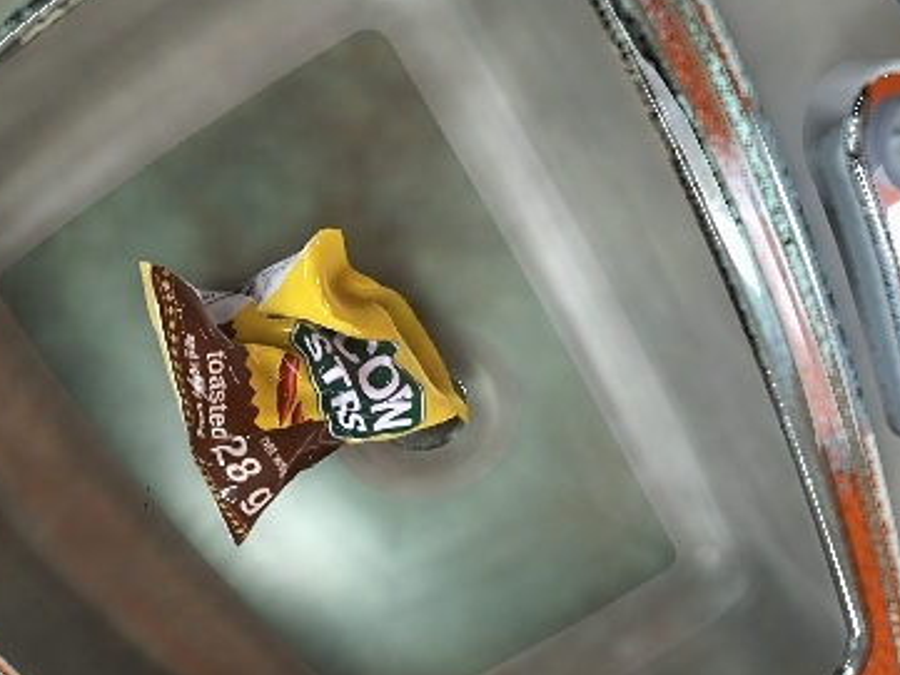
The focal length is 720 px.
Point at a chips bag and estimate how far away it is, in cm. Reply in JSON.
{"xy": [332, 379], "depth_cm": 25.9}
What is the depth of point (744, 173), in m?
0.20
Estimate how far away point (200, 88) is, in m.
0.28
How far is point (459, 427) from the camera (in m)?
0.34
